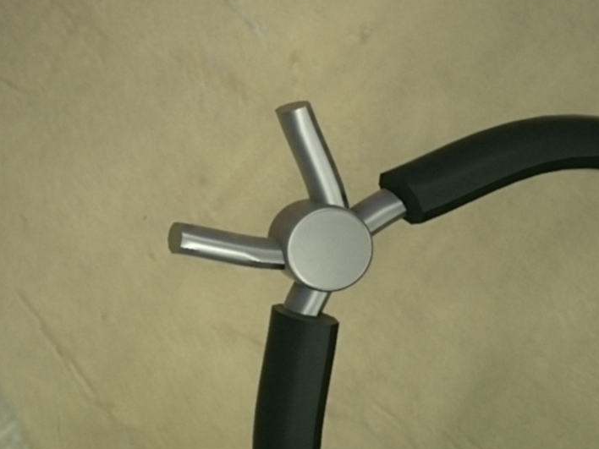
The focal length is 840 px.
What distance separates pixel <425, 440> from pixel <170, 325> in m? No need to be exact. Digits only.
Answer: 0.08
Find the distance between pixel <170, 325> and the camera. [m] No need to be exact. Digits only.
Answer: 0.24
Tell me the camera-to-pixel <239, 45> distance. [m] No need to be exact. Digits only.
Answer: 0.25
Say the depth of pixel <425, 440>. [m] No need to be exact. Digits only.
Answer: 0.24
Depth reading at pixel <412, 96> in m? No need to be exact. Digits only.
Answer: 0.25
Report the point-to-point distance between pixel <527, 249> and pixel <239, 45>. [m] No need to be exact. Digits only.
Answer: 0.10
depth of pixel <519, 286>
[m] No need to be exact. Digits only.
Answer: 0.24
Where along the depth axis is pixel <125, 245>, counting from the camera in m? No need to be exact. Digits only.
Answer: 0.24
